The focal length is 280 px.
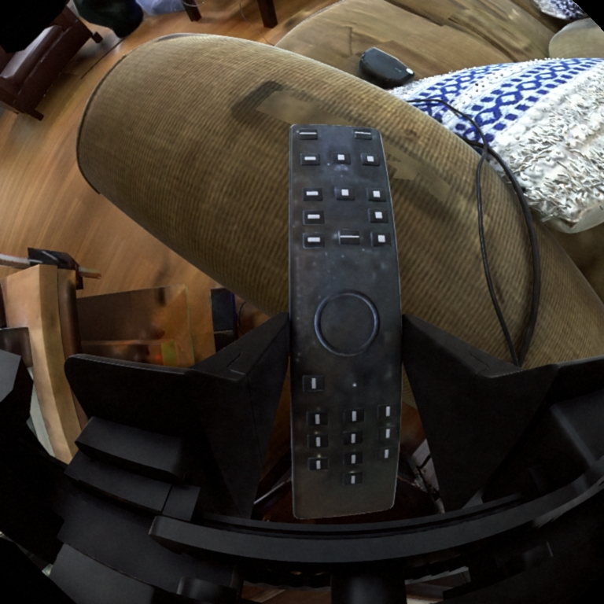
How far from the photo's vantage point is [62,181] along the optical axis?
98.4cm

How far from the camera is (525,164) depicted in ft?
0.54

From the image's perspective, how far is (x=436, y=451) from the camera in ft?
0.23

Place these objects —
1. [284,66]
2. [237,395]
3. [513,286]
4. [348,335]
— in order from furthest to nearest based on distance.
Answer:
1. [284,66]
2. [513,286]
3. [348,335]
4. [237,395]

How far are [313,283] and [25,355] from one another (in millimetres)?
276

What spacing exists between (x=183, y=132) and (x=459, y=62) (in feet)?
1.91

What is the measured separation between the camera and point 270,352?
0.07 m

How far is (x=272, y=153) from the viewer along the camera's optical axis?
6.56 inches

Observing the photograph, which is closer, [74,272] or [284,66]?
[284,66]

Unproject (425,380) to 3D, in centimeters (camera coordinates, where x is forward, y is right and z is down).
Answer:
(8.0, 3.9, 2.5)

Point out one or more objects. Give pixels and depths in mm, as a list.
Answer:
- black remote control (340, 313): 99 mm

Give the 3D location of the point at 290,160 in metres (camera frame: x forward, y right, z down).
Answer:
(0.103, -0.005, -0.057)

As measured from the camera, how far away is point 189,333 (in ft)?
2.56

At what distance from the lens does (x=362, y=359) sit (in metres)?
0.10

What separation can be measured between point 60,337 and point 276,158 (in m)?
0.25

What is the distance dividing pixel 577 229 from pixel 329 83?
0.735ft

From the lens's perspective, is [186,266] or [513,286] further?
[186,266]

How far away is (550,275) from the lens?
156 mm
